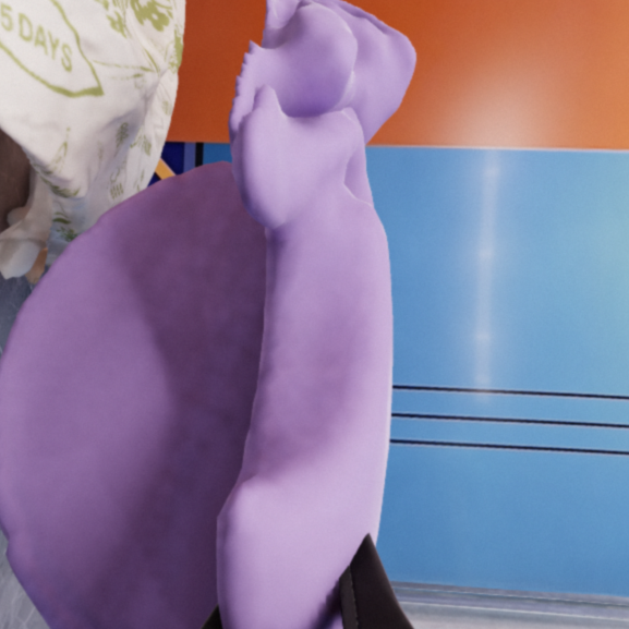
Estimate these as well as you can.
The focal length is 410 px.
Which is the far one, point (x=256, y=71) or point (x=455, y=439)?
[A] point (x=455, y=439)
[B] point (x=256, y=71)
A

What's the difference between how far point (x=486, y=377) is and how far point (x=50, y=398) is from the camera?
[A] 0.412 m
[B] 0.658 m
A

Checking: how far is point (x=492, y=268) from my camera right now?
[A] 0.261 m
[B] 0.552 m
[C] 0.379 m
B

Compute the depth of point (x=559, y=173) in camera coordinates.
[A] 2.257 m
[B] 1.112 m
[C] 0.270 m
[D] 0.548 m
D

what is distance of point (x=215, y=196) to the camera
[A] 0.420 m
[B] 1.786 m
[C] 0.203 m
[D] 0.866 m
C

